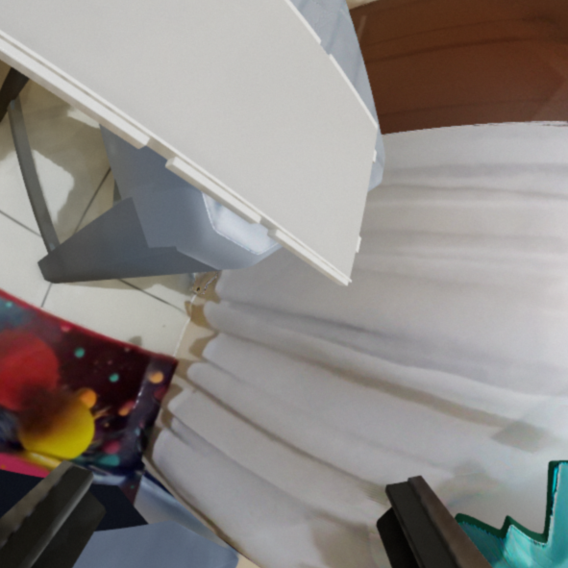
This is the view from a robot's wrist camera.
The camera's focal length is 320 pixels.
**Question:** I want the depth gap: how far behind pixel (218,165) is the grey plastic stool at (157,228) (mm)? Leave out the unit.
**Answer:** 31

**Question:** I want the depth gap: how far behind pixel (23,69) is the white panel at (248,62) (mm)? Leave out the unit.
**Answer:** 82

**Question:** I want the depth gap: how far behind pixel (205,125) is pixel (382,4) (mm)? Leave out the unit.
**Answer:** 659

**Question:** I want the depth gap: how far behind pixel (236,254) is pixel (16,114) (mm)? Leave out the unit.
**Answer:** 101

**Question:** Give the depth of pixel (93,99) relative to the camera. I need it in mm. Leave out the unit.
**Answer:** 95

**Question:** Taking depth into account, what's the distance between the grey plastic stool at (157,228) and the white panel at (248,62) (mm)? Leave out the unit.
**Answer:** 113

